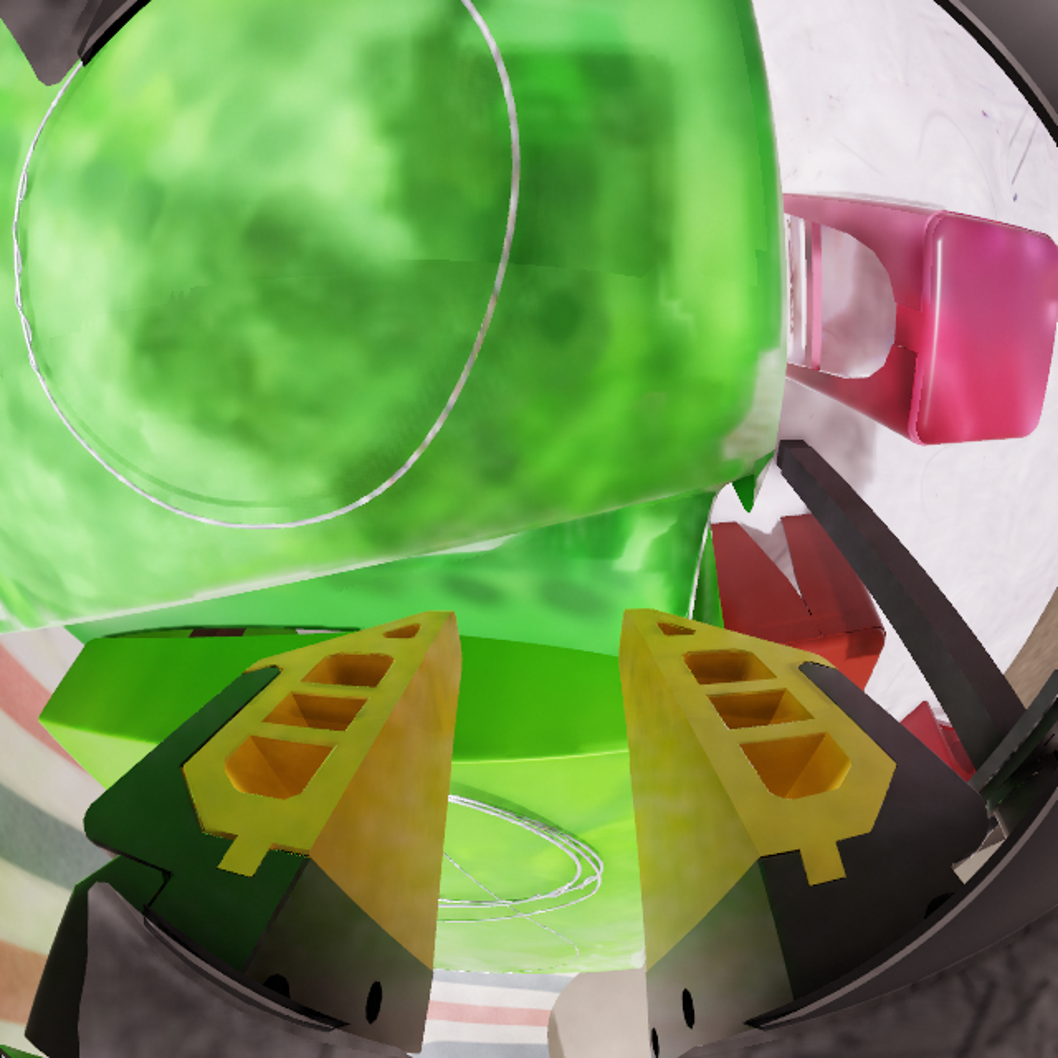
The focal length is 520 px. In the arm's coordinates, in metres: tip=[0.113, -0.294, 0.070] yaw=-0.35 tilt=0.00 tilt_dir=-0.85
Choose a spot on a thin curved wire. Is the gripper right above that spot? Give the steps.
Thin curved wire: at (15, 252)
Spot straight below the gripper: (539, 482)
Error right in the picture ≈ -0.144 m
Error up in the picture ≈ 0.094 m
Picture right, in the arm's axes = (cos(yaw), sin(yaw)) = (cos(-0.35), sin(-0.35)) = (0.939, -0.343)
Picture up, in the arm's axes = (-sin(yaw), cos(yaw)) = (0.343, 0.939)
Move = error right * picture right + error up * picture up = -0.144 * (0.939, -0.343) + 0.094 * (0.343, 0.939) = (-0.103, 0.138) m
Goal = tip + move = (0.113, -0.294) + (-0.103, 0.138) = (0.010, -0.156) m
Length of the move = sqrt((-0.103)^2 + 0.138^2) = 0.172 m
Lined up (within 0.02 m)? 0.172 >= 0.02, so no
